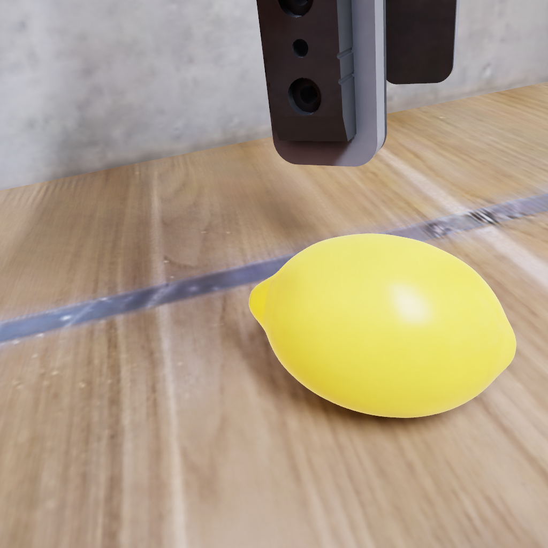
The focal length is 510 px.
quick q: point (320, 389) under 9 centimetres from the cam? True or false?
False
Which sits in front relative to the camera, point (412, 525) or point (245, 87)?
Point (412, 525) is in front.
Quick one: depth of the yellow lemon at (343, 326)?
Roughly 14.4 centimetres.
I need to know: is point (424, 546) over 20 centimetres from the camera? True or false?
False
Estimate the distance between the camera and point (210, 520).
About 15.0 centimetres.
distance from camera to point (51, 5)?
Around 37.8 centimetres.
